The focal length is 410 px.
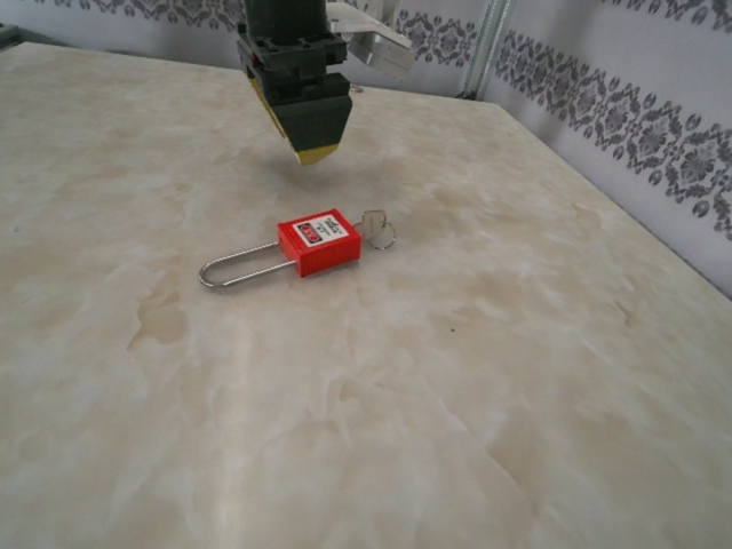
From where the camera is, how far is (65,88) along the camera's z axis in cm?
45.2

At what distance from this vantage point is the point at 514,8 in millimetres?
662

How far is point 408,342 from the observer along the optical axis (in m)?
0.243

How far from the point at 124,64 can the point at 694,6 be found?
648mm

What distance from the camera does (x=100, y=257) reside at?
25.5 cm

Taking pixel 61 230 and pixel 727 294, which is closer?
pixel 61 230

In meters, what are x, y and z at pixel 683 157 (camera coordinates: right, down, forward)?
(0.299, -0.111, 0.388)

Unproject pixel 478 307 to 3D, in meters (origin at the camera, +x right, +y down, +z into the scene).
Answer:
(0.076, 0.022, 0.278)

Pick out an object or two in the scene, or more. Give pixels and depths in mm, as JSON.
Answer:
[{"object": "key", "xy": [367, 229], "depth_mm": 300}, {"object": "red padlock", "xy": [335, 244], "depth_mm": 268}]

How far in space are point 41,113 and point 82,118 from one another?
0.036 meters

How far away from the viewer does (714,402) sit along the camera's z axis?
0.806 feet

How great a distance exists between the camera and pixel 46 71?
0.481 meters

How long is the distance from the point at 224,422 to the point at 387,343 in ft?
0.317

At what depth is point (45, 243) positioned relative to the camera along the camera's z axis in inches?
10.14

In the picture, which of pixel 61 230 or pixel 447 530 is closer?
pixel 447 530

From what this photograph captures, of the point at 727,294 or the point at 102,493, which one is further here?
the point at 727,294

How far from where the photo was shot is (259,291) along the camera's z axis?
10.06 inches

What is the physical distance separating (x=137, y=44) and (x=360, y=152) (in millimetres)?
463
